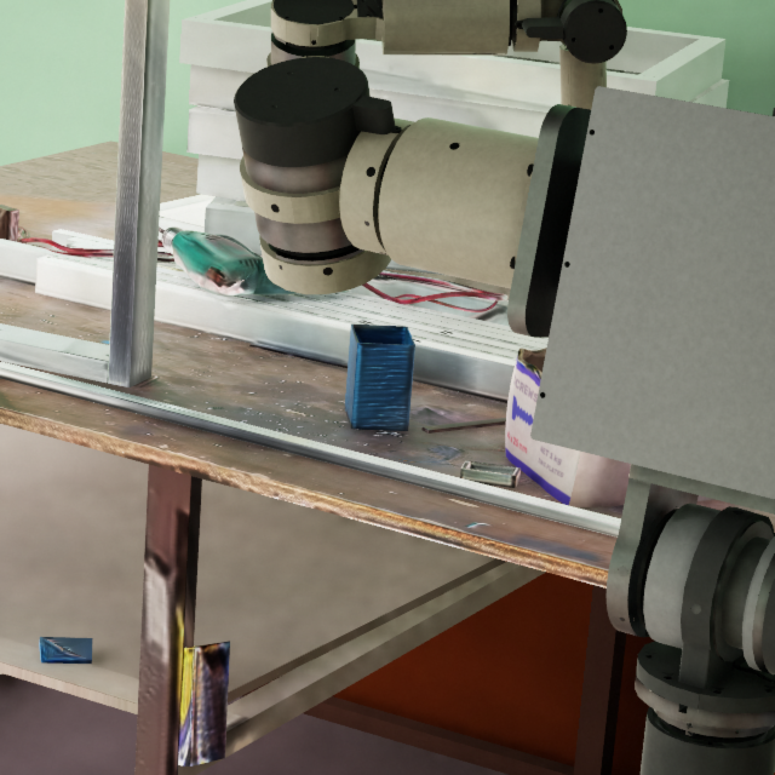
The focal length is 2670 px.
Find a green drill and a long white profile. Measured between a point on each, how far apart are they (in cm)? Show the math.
Green drill: pixel (233, 259), depth ≈ 298.8 cm
Long white profile: pixel (285, 328), depth ≈ 294.8 cm
Difference in the image plane ≈ 9.8 cm
Depth difference = 298.8 - 294.8 = 4.0 cm
Distance = sqrt(difference in the image plane^2 + depth difference^2) = sqrt(9.8^2 + 4.0^2) = 10.6 cm
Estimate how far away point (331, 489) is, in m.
2.512
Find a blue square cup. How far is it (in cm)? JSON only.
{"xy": [383, 378], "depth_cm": 268.7}
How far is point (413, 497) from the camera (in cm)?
251.0
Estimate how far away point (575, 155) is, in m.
2.000
